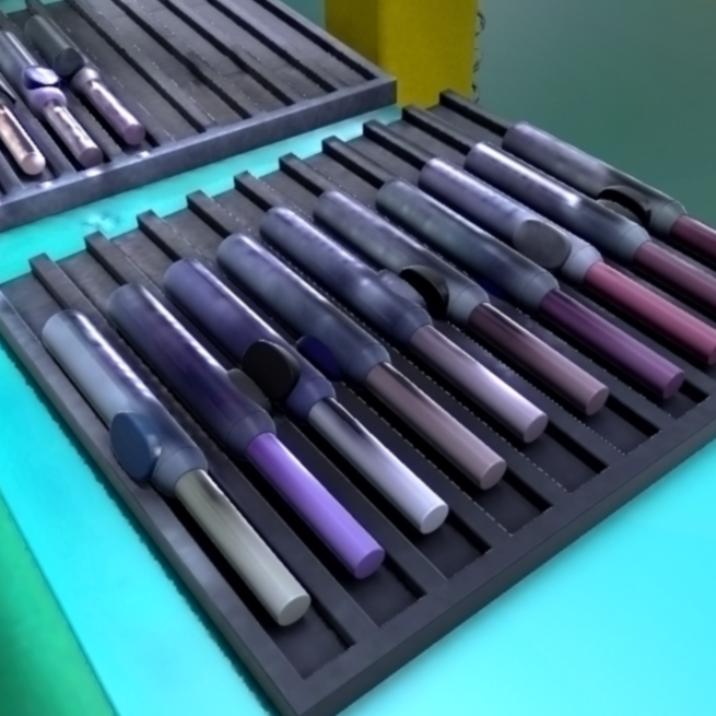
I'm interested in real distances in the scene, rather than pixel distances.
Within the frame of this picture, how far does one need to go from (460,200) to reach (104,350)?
0.771ft

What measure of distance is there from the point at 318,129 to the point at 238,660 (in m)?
0.435

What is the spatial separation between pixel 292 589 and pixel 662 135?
2009 millimetres

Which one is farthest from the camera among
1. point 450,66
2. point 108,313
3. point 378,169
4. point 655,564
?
point 450,66

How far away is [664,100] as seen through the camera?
2250 millimetres

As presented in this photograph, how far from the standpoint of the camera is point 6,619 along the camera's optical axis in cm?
38.8

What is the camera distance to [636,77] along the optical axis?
7.685 ft

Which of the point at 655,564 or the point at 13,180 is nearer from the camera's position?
the point at 655,564

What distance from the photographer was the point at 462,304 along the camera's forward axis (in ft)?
1.576

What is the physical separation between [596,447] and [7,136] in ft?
1.492

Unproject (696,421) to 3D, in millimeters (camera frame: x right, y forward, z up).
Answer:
(160, 433, -30)

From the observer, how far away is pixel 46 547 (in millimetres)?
410

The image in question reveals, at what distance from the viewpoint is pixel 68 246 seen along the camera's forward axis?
22.97 inches

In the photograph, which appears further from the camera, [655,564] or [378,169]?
[378,169]

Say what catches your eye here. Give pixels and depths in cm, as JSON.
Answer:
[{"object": "grey-blue cylinder", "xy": [139, 433], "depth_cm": 40.6}]

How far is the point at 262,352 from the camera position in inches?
17.57

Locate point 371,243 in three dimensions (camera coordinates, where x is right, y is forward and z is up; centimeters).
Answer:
(0.7, 52.4, 6.6)

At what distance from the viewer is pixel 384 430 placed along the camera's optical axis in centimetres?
43.3
